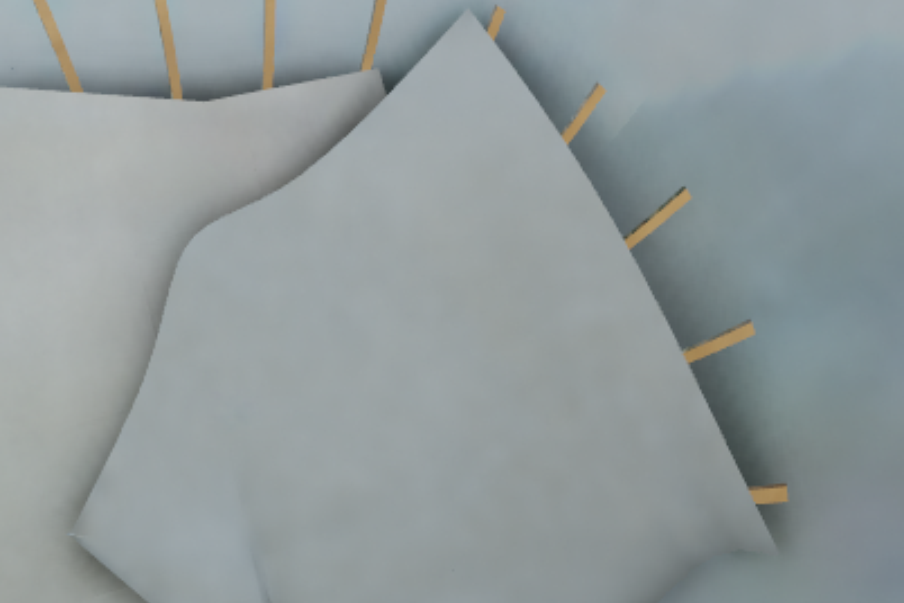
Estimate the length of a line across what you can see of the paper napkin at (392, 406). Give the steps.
Actual span ≈ 12.4 cm
Edge pixels: (104, 564), (640, 271)
Span in the image = √((640 − 104)² + (564 − 271)²) = 611 px
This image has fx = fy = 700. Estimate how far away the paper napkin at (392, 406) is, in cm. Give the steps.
Depth = focal length × actual span ÷ span in the image = 700 × 12.4 ÷ 611 = 14.2 cm
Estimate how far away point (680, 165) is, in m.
0.131
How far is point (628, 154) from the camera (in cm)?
14.1
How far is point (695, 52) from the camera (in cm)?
12.0
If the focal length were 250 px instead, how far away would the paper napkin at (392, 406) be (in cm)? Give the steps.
Depth = focal length × actual span ÷ span in the image = 250 × 12.4 ÷ 611 = 5.1 cm
